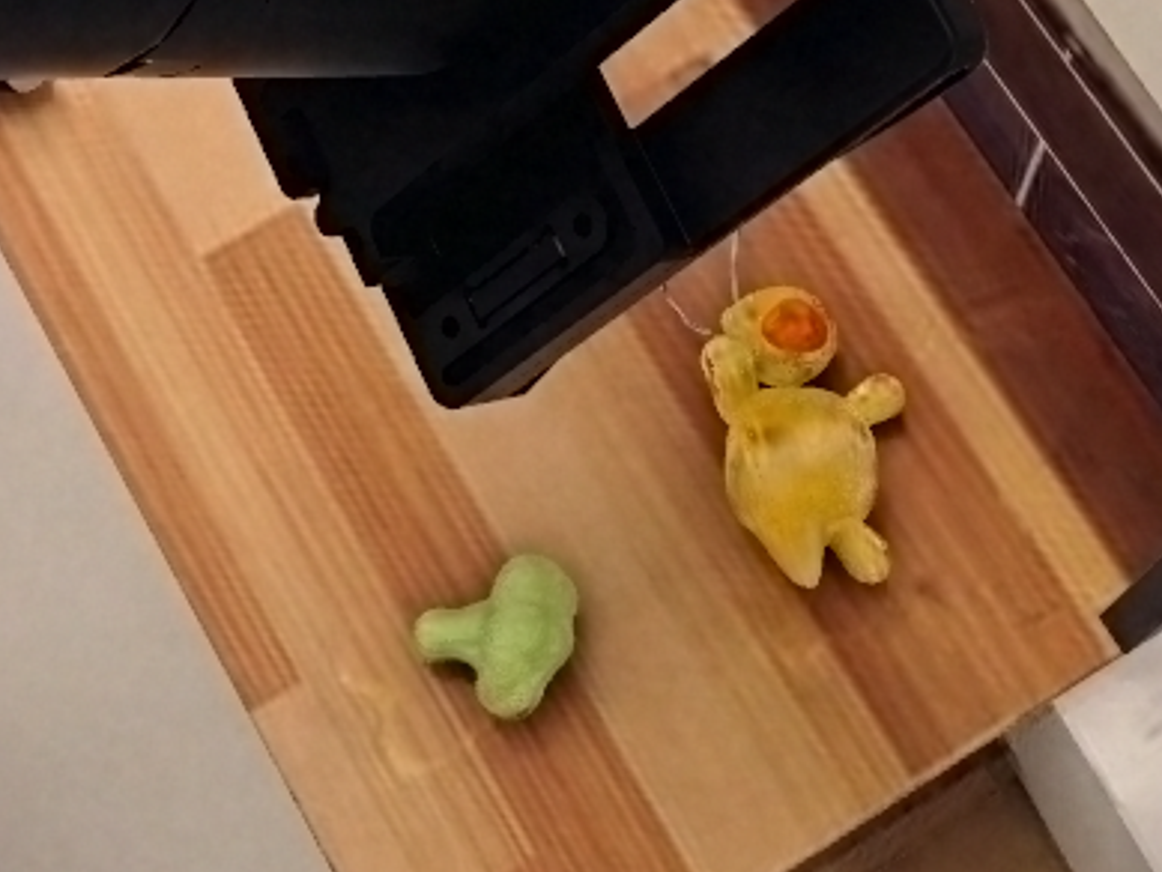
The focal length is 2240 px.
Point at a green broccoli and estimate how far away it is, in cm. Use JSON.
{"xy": [536, 592], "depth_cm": 55.8}
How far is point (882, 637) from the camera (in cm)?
57.9
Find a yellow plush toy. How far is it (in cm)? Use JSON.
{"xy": [787, 338], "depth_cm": 57.3}
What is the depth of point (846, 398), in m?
0.59
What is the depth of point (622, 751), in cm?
56.8
